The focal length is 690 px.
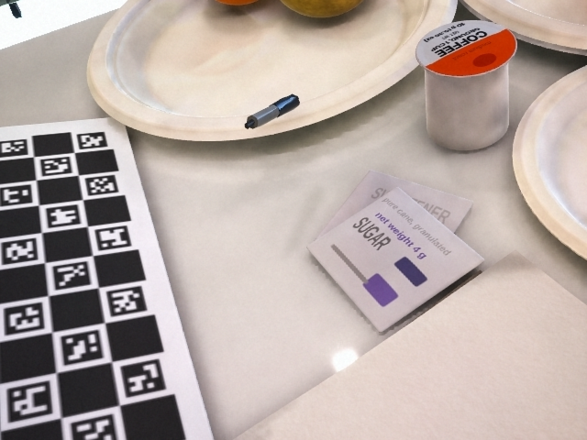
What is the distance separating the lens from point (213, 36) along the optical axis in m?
0.439

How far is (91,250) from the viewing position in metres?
0.304

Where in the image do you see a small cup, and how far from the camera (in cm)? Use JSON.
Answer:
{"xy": [460, 124], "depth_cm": 31.0}

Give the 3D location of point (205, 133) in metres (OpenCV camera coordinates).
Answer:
(-0.044, -0.043, 0.343)

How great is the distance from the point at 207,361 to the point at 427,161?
0.138 metres

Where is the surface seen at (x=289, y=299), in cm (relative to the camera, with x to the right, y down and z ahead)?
(-0.2, 3.3, 28.3)

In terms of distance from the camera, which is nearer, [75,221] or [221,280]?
[221,280]

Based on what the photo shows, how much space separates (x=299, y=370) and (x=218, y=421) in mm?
35

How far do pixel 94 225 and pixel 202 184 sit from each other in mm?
57

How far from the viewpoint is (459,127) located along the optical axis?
0.311m

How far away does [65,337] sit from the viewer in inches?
10.49

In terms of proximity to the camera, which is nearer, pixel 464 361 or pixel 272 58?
pixel 464 361

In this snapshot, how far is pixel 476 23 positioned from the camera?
311 mm

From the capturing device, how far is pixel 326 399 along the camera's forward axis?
0.789ft

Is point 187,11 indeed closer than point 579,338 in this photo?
No

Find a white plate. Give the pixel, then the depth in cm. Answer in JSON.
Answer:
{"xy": [571, 49], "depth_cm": 33.3}

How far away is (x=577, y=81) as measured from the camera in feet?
1.042

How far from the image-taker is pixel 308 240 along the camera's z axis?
0.995 ft

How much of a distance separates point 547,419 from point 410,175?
131mm
